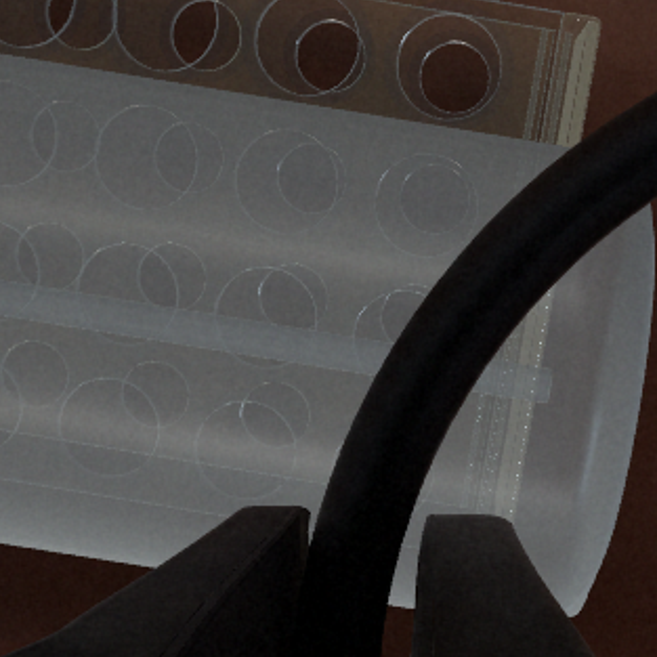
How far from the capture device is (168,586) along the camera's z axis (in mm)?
73

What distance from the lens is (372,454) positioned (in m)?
0.086

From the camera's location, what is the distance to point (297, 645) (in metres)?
0.088

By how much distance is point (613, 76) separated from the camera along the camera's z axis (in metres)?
0.216

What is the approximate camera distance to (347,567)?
86 mm

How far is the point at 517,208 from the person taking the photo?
3.32 inches

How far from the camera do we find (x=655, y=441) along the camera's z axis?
0.222 m
